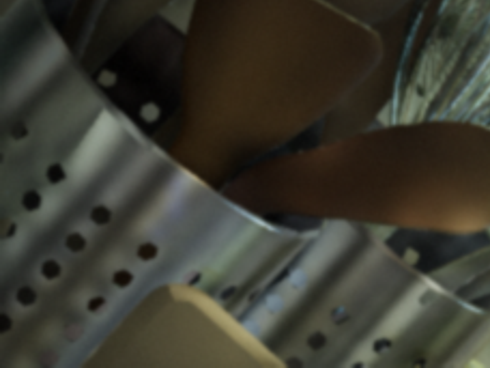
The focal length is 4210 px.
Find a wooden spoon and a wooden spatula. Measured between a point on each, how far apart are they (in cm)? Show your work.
Wooden spoon: at (441, 156), depth ≈ 134.4 cm
Wooden spatula: at (231, 110), depth ≈ 133.2 cm
Gap across the image ≈ 6.8 cm
Depth gap = 134.4 - 133.2 = 1.2 cm
Distance = sqrt(gap across the image^2 + depth gap^2) = sqrt(6.8^2 + 1.2^2) = 6.9 cm
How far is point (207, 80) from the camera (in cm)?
132.8
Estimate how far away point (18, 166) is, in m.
1.280
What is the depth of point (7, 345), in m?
1.288
